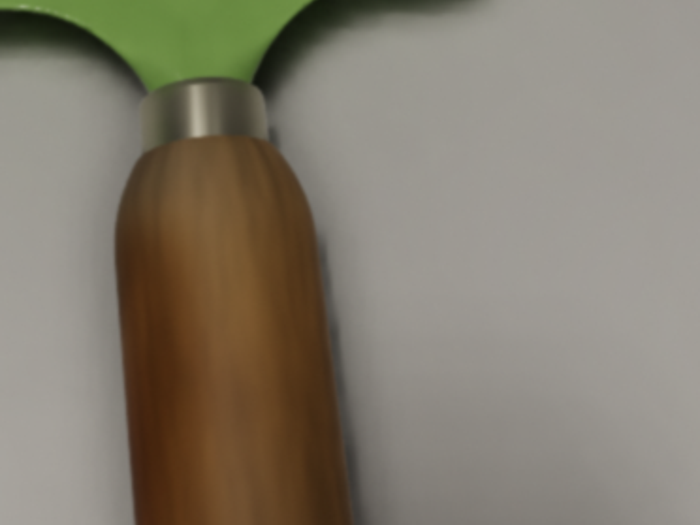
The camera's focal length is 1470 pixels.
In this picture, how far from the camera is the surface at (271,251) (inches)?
5.8

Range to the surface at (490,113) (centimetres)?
17.5

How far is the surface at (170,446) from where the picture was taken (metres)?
0.142

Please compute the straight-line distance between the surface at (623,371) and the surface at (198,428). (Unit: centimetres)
5.2

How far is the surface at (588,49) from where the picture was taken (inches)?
7.0

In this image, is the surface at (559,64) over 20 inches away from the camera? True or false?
False.

